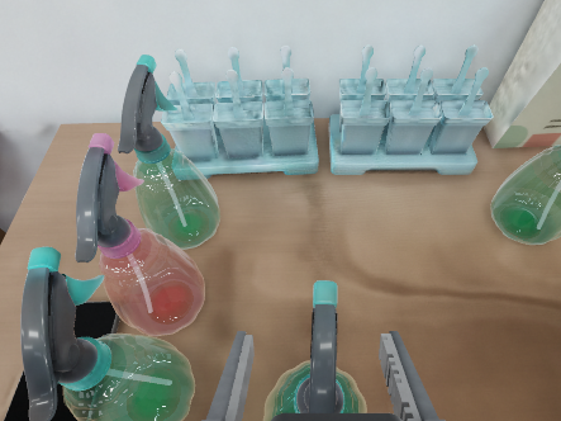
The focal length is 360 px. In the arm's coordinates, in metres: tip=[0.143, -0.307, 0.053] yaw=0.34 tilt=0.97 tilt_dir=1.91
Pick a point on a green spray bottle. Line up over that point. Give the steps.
Green spray bottle: pixel (559, 181)
Where the gripper would land: (315, 365)
Error right in the picture ≈ 0.253 m
Error up in the picture ≈ 0.197 m
Picture right, in the arm's axes = (cos(yaw), sin(yaw)) = (cos(0.34), sin(0.34)) = (0.943, 0.333)
Picture up, in the arm's axes = (-sin(yaw), cos(yaw)) = (-0.333, 0.943)
Move = error right × picture right + error up × picture up = 0.253 × (0.943, 0.333) + 0.197 × (-0.333, 0.943) = (0.173, 0.270) m
Target = tip + move = (0.143, -0.307) + (0.173, 0.270) = (0.316, -0.037) m
Length of the move = √(0.173² + 0.270²) = 0.321 m
Lined up before the move (within 0.02 m)? 0.321 ≥ 0.02, so no
